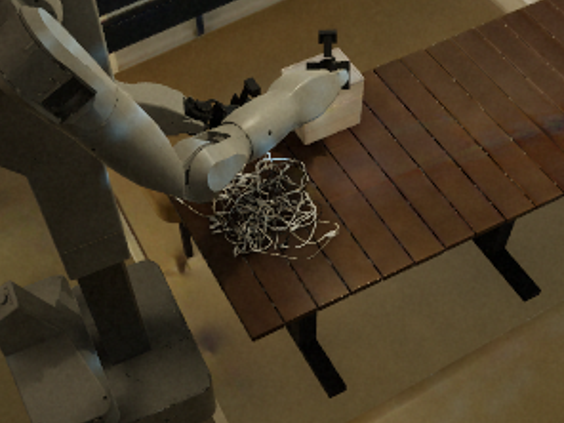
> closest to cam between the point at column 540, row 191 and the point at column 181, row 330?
point at column 540, row 191
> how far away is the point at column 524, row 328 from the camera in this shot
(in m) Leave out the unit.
2.1
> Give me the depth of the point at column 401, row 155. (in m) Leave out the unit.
2.1
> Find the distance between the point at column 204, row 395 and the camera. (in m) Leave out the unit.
2.2
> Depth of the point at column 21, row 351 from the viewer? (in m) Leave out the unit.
2.0
